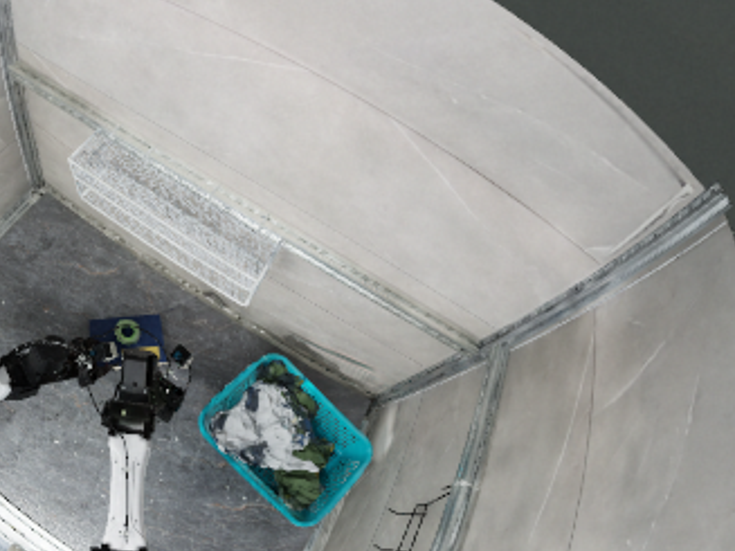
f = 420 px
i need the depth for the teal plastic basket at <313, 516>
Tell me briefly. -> Its depth is about 83.1 cm.
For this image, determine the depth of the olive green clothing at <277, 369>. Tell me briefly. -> 95.1 cm, roughly.
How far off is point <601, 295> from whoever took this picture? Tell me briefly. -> About 57.7 cm.
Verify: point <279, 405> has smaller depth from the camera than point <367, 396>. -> Yep
